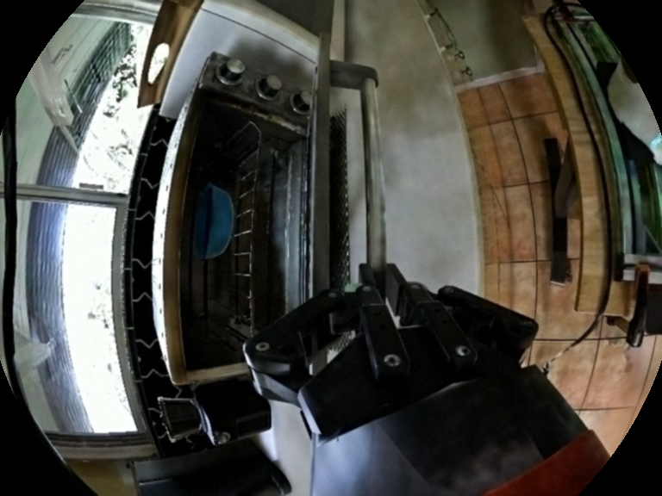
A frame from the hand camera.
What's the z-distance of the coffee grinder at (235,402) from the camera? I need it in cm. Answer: roughly 48.1 centimetres
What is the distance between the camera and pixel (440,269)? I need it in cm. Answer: roughly 26.3 centimetres
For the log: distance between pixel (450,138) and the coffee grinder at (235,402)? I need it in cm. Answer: roughly 68.9 centimetres
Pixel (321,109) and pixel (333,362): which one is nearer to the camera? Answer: pixel (333,362)
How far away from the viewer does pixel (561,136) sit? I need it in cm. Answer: roughly 67.0 centimetres
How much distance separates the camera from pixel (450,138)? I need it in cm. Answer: roughly 25.6 centimetres
